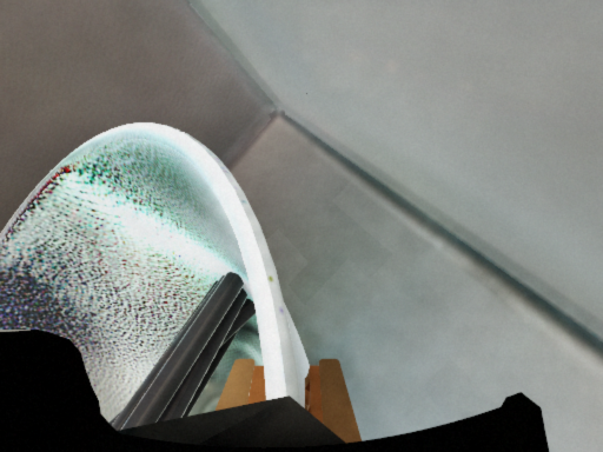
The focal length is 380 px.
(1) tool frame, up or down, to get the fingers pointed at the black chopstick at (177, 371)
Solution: Down.
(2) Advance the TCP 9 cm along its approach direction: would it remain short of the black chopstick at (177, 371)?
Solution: No.
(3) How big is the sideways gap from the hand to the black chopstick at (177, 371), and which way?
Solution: 4.1 cm to the left.
